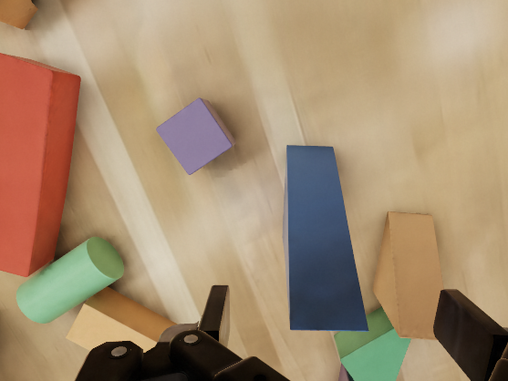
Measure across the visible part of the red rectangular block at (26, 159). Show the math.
Actual span ≈ 15.0 cm
Edges: (12, 273), (38, 62)
Span in pixels = √((38 − 12)² + (273 − 62)²) = 213 px
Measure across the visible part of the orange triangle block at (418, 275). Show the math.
Actual span ≈ 5.4 cm
Edges: (375, 272), (442, 278)
Span in pixels = √((442 − 375)² + (278 − 272)²) = 67 px
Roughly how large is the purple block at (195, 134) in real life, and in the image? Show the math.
Actual span ≈ 3.7 cm
Edges: (179, 111), (213, 159)
Span in pixels = √((213 − 179)² + (159 − 111)²) = 59 px
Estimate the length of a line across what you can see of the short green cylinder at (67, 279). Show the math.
Actual span ≈ 3.8 cm
Edges: (55, 260), (82, 301)
Span in pixels = √((82 − 55)² + (301 − 260)²) = 49 px
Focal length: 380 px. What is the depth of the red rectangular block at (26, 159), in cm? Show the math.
Depth = focal length × actual span / span in pixels = 380 × 15.0 / 213 = 26.8 cm
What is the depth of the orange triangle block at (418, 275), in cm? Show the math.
Depth = focal length × actual span / span in pixels = 380 × 5.4 / 67 = 30.6 cm
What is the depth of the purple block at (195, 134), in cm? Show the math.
Depth = focal length × actual span / span in pixels = 380 × 3.7 / 59 = 23.8 cm
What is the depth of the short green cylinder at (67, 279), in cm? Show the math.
Depth = focal length × actual span / span in pixels = 380 × 3.8 / 49 = 29.5 cm
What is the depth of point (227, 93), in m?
0.282
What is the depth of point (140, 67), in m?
0.276
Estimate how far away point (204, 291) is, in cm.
33.2
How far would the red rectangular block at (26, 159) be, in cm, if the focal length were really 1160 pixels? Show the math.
Depth = focal length × actual span / span in pixels = 1160 × 15.0 / 213 = 81.7 cm
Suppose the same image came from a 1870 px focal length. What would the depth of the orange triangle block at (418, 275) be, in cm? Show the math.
Depth = focal length × actual span / span in pixels = 1870 × 5.4 / 67 = 150.7 cm
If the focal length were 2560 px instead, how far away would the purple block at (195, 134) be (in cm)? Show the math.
Depth = focal length × actual span / span in pixels = 2560 × 3.7 / 59 = 160.5 cm
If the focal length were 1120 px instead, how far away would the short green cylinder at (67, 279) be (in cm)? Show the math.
Depth = focal length × actual span / span in pixels = 1120 × 3.8 / 49 = 86.9 cm
